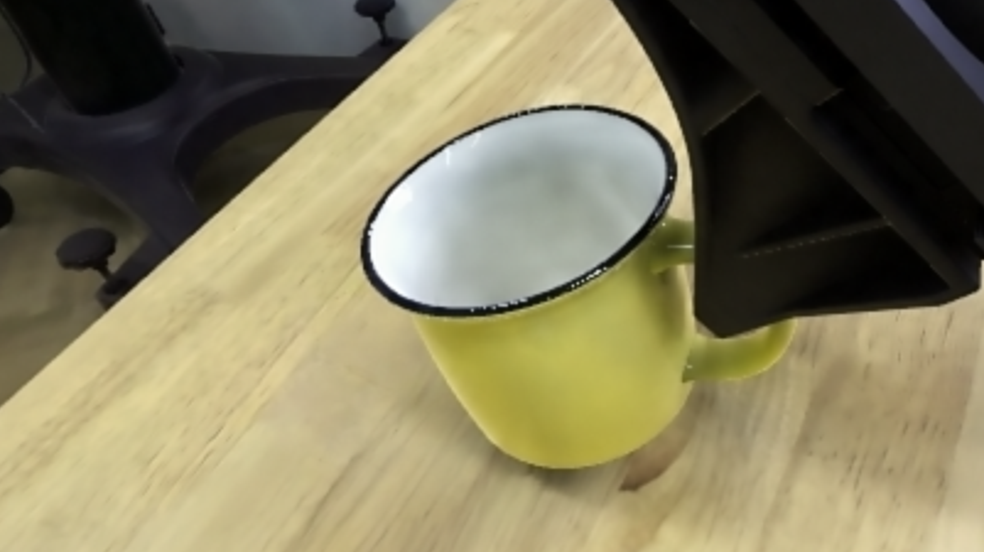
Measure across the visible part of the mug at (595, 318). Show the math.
Real size ≈ 11.8 cm
Opposite edges: (462, 132), (669, 422)
Size in the image = √((669 − 462)² + (422 − 132)²) = 356 px
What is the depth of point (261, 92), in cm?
143.3
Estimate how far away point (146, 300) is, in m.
0.370
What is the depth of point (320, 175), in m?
0.420
